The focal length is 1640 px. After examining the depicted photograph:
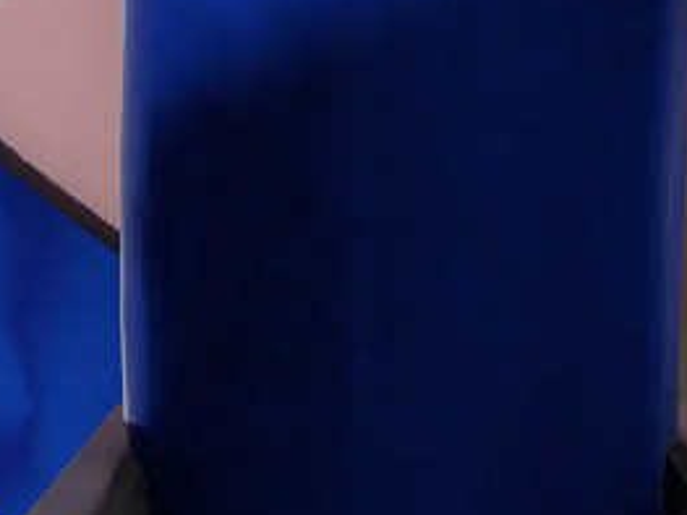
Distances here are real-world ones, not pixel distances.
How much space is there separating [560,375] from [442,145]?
2.5 cm

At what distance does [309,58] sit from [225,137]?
0.036ft

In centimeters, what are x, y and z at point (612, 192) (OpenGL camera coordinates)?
(2.5, 0.6, -15.2)

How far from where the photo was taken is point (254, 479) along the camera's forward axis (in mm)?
156

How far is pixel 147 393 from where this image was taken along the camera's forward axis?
162 mm

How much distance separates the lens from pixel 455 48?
14.6cm

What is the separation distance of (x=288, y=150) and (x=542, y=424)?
0.116 feet

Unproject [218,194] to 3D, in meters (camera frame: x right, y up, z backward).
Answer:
(-0.012, 0.006, -0.152)

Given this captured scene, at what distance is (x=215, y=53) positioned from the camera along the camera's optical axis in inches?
5.89

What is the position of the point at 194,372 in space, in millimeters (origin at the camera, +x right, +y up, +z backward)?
(-14, -11, -157)

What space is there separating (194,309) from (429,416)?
0.02 m

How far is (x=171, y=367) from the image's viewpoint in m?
0.16

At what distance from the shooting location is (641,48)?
0.15 meters

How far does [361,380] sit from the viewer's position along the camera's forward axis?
15.1cm

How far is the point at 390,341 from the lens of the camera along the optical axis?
0.492 ft

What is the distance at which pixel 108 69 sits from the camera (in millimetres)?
226
